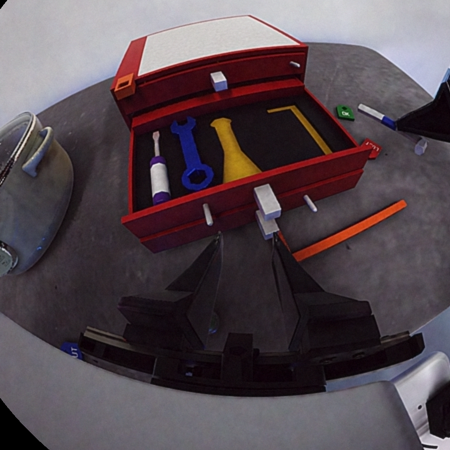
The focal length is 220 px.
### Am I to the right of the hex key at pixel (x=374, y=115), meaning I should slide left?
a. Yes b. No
b

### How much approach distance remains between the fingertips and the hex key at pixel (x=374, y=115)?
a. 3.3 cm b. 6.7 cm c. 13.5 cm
c

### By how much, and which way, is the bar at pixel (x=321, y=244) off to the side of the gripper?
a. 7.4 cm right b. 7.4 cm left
a

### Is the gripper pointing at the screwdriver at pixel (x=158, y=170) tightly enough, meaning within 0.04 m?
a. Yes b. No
b

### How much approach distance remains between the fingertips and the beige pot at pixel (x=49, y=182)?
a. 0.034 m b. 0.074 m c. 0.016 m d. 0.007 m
b

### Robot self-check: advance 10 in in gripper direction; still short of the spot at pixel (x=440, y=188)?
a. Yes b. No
b

